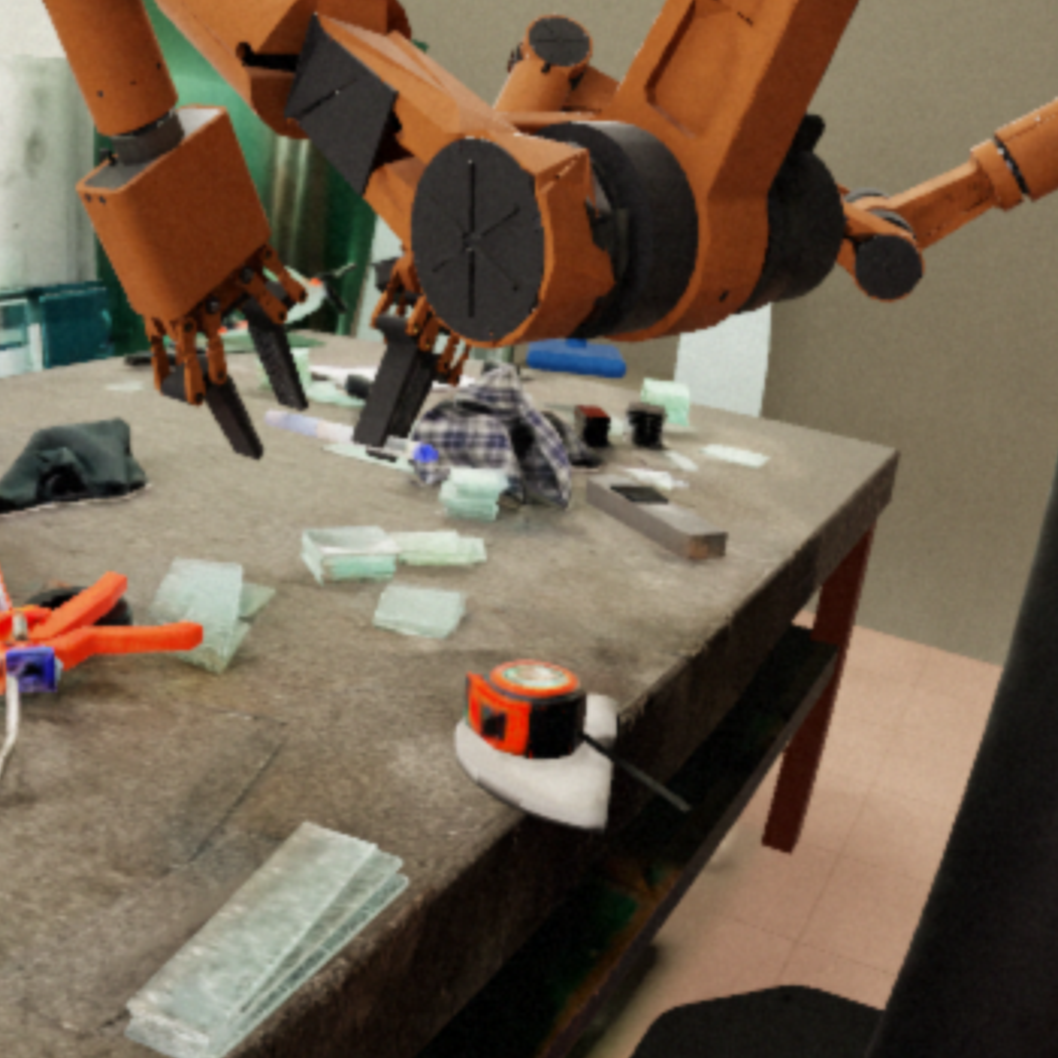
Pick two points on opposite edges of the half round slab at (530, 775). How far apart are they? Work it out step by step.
True span ≈ 9.3 cm
Opposite edges: (456, 760), (612, 792)
Span in the image = √((612 - 456)² + (792 - 760)²) = 159 px
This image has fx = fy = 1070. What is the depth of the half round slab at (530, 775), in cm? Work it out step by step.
Depth = focal length · true span / span in the image = 1070 · 9.3 / 159 = 62.6 cm
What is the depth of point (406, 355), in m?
0.65
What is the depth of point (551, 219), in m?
0.25
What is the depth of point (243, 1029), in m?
0.40
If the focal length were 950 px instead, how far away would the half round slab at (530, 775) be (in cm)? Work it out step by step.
Depth = focal length · true span / span in the image = 950 · 9.3 / 159 = 55.6 cm
